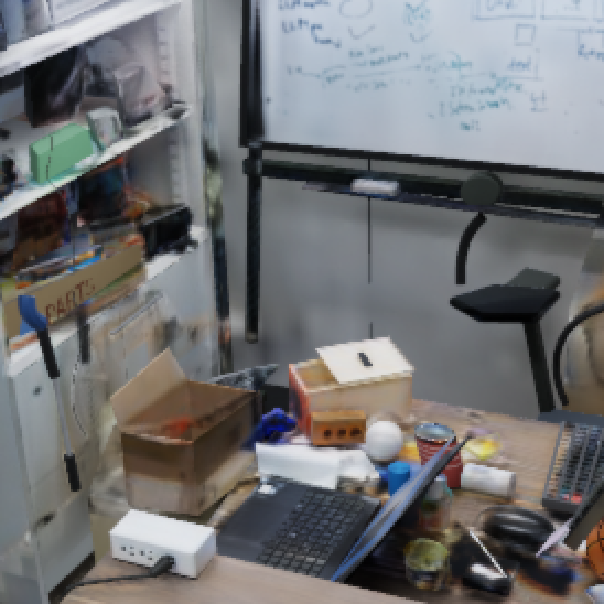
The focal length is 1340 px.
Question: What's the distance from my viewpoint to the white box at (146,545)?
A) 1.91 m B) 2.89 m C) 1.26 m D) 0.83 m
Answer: A

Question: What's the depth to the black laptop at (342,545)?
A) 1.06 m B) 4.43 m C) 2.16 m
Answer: C

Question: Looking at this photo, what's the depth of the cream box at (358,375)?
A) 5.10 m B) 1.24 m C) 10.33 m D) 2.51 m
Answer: D

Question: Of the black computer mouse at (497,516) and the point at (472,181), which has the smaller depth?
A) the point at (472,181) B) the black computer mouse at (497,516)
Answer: B

